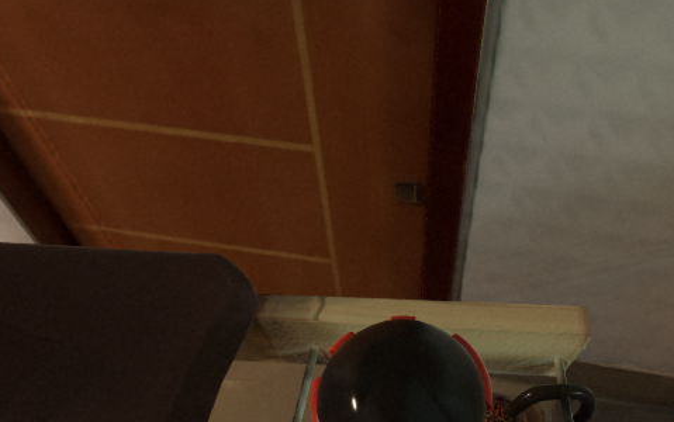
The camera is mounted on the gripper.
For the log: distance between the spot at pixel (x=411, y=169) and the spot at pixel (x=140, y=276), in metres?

Just about 0.71 metres.

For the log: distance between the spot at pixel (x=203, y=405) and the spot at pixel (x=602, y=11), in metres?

Just about 0.68 metres.

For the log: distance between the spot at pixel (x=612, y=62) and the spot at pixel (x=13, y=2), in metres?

Just about 0.99 metres.

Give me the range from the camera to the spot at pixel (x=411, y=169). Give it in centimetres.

Close to 96 centimetres.

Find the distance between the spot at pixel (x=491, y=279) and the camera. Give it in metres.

Close to 1.00 metres.

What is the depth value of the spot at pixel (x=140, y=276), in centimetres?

Roughly 31 centimetres from the viewpoint.

